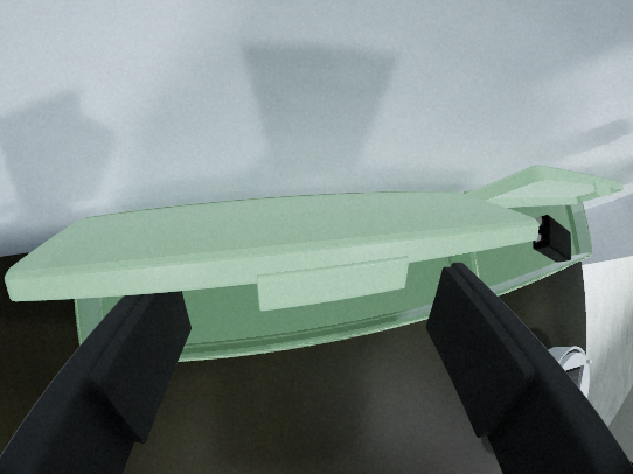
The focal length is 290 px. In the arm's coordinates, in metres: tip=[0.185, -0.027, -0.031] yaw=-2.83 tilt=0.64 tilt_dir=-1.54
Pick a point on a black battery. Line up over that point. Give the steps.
Black battery: at (552, 237)
Spot straight below the gripper: (283, 299)
Offset right in the picture ≈ 0.197 m
Offset up in the picture ≈ 0.033 m
Picture right, in the arm's axes = (cos(yaw), sin(yaw)) = (cos(-2.83), sin(-2.83)) = (-0.952, -0.307)
Picture up, in the arm's axes = (-sin(yaw), cos(yaw)) = (0.307, -0.952)
Move = offset right × picture right + offset up × picture up = 0.197 × (-0.952, -0.307) + 0.033 × (0.307, -0.952) = (-0.177, -0.092) m
Target = tip + move = (0.185, -0.027) + (-0.177, -0.092) = (0.008, -0.119) m
Length of the move = √((-0.177)² + (-0.092)²) = 0.199 m
Lined up to begin with (within 0.02 m)? 0.199 ≥ 0.02, so no
